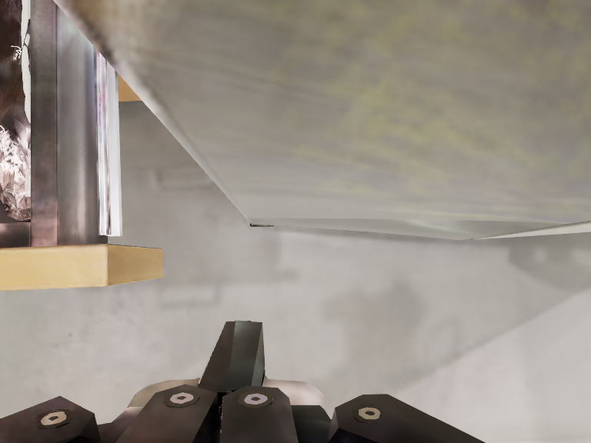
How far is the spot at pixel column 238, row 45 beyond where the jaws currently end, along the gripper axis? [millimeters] 55
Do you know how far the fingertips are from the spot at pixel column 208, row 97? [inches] 5.2
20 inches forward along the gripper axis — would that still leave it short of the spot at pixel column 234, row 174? No
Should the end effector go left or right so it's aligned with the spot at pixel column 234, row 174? left
